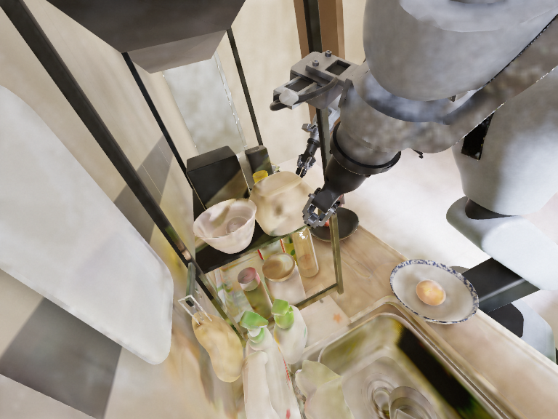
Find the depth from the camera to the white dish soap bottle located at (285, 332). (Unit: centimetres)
Roughly 45.8 cm.
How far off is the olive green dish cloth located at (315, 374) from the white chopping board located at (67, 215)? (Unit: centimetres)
Just about 38.4 cm.
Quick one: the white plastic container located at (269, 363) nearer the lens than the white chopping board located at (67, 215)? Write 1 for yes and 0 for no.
0
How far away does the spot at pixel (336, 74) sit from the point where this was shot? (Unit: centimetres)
The camera is 17.5 cm from the spot at pixel (336, 74).
